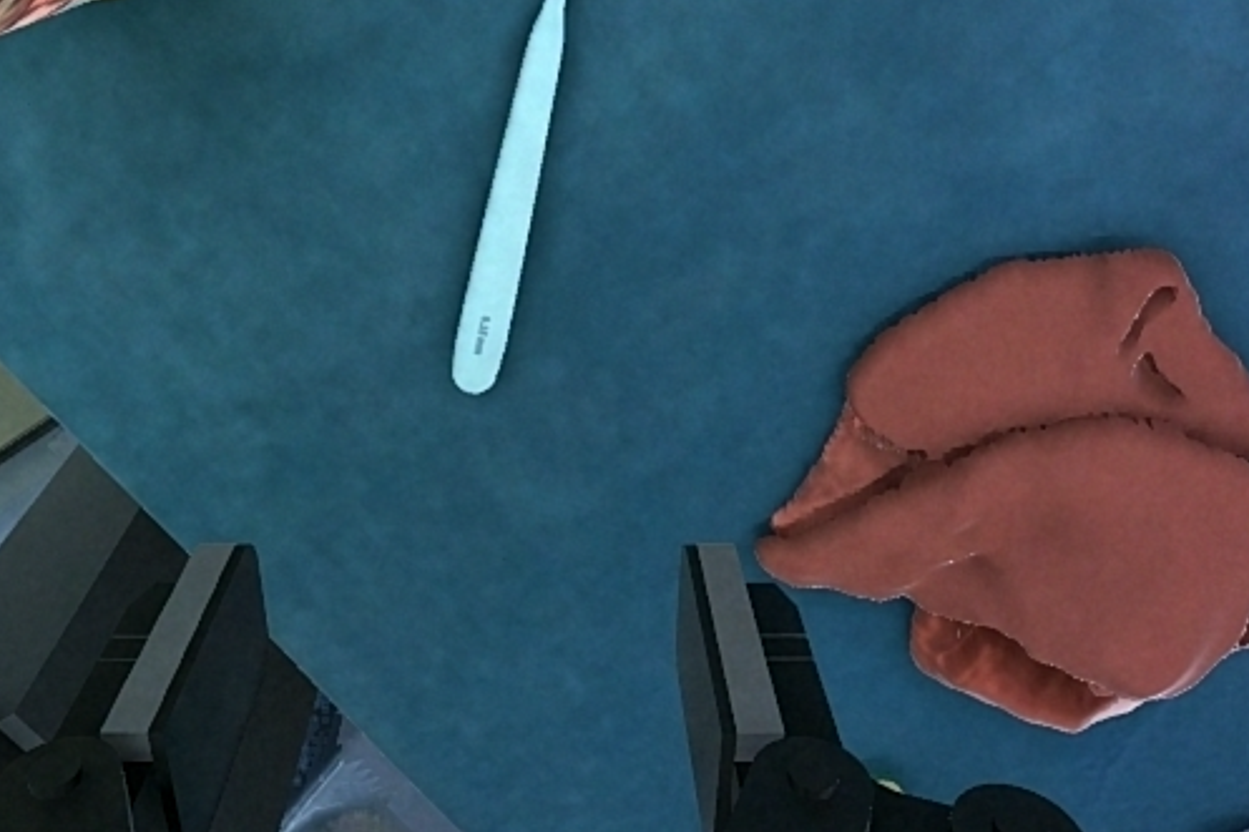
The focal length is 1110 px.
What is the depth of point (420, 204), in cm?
32.7
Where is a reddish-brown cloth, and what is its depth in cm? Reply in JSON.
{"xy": [958, 426], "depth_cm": 34.1}
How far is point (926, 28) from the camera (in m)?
0.306
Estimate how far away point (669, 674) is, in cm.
40.4
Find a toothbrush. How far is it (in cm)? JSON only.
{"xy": [473, 373], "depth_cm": 34.4}
